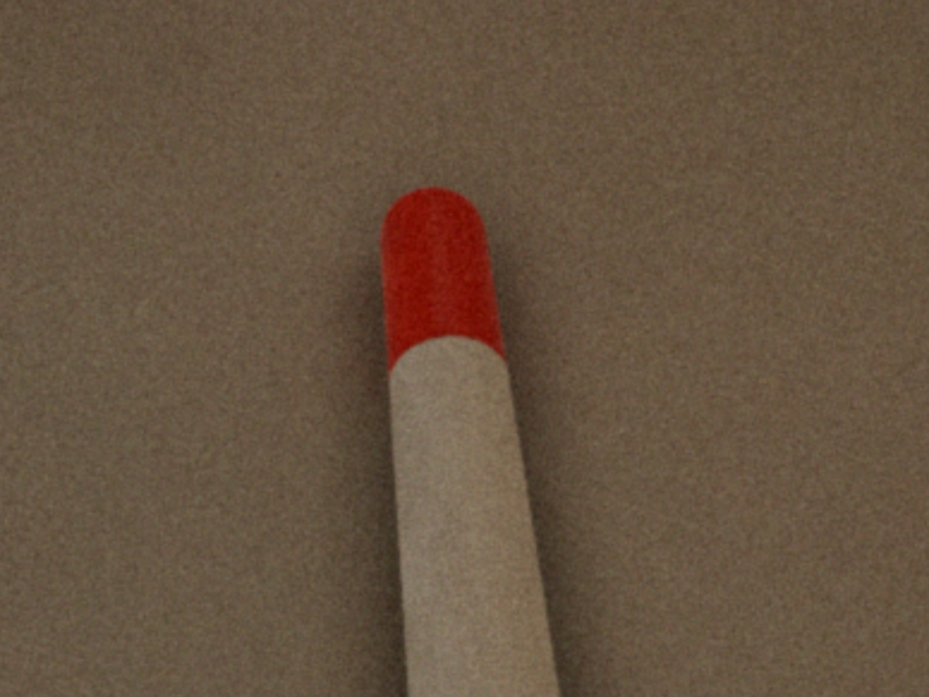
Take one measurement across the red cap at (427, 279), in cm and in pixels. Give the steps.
Physical span ≈ 1.0 cm
Edge pixels: (383, 286), (490, 270)
Span in the image = √((490 - 383)² + (286 - 270)²) = 108 px
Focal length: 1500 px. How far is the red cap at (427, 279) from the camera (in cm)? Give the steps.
Depth = focal length · physical span / span in the image = 1500 · 1.0 / 108 = 13.9 cm
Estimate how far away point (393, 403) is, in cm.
13.1
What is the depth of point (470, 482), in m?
0.120
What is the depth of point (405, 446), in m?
0.126
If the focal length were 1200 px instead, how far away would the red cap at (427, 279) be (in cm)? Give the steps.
Depth = focal length · physical span / span in the image = 1200 · 1.0 / 108 = 11.1 cm
